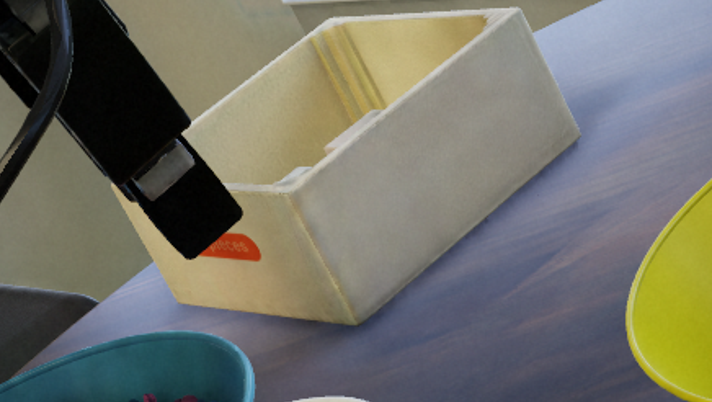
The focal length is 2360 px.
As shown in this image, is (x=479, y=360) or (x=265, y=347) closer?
(x=479, y=360)

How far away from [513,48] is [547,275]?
0.370 feet

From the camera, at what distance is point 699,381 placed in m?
0.644

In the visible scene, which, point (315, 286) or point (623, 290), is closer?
point (623, 290)

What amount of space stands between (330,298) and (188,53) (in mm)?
1493

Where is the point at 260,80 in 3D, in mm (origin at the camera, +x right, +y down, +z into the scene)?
(-41, -51, 1002)

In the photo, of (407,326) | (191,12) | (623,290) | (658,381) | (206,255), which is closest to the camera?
(658,381)

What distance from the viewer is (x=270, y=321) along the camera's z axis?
92.9cm

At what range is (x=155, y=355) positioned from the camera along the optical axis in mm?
788

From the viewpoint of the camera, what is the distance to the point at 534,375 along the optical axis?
788 mm

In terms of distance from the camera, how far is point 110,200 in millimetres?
2483

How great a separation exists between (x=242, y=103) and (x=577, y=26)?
0.540ft

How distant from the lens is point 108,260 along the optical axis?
248.4 cm

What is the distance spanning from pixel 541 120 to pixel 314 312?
0.120 m

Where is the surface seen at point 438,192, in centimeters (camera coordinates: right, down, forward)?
(3.2, -0.3, 90.2)

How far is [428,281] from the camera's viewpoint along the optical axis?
892 millimetres

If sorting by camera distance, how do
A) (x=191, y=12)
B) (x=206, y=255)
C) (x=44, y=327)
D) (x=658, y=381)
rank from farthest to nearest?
1. (x=191, y=12)
2. (x=44, y=327)
3. (x=206, y=255)
4. (x=658, y=381)

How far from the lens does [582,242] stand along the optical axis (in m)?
0.861

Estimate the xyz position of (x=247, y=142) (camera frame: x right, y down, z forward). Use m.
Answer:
(-0.046, -0.025, 0.999)

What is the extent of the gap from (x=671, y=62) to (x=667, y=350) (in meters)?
0.346

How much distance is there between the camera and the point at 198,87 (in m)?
2.387

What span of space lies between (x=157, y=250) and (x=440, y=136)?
14.0 cm

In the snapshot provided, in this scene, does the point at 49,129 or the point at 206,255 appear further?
the point at 49,129
